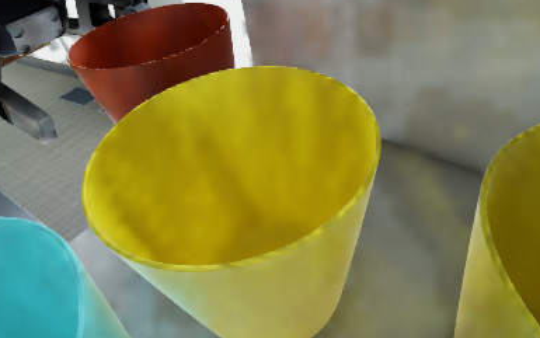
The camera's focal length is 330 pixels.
Operator: I'm wondering how far the yellow cup located at x=274, y=253 is from pixel x=528, y=288. In cm, please. Reply in plain English.
Robot: About 10.6 centimetres apart.
Operator: Can you see whether pixel x=519, y=110 or the yellow cup located at x=274, y=253 is farther from the camera? Reply in plain English.
Robot: Pixel x=519, y=110 sits farther back.
Operator: What depth does the camera see pixel x=491, y=117 at (cm)? Reply in plain English.
Robot: Looks like 15.1 centimetres.
Operator: Report the depth value at pixel x=191, y=337. In cm, please. Reply in plain English.
Robot: The depth is 13.7 centimetres.
